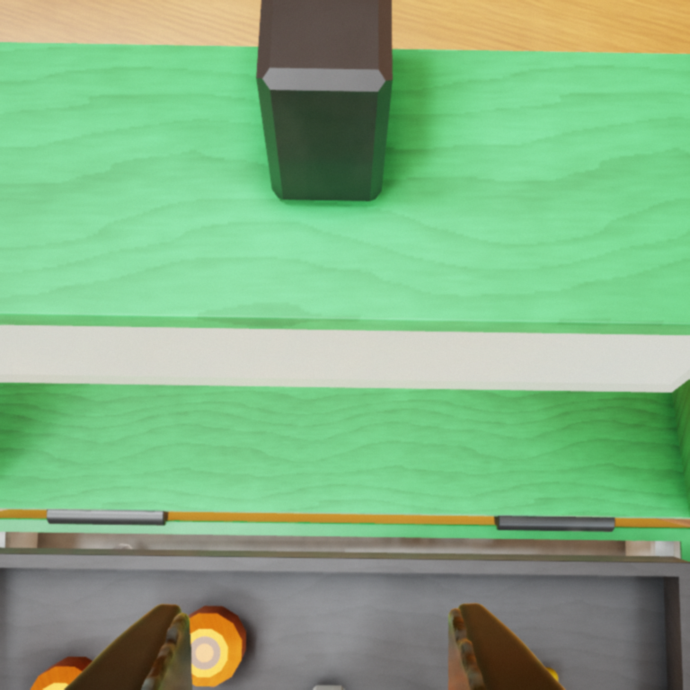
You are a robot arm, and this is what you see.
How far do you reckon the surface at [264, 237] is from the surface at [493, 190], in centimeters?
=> 3 cm
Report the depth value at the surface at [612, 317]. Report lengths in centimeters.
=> 10 cm
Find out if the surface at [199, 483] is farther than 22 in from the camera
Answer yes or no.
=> no
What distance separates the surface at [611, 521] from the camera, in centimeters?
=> 23 cm
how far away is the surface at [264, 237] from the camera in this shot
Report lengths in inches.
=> 4 in
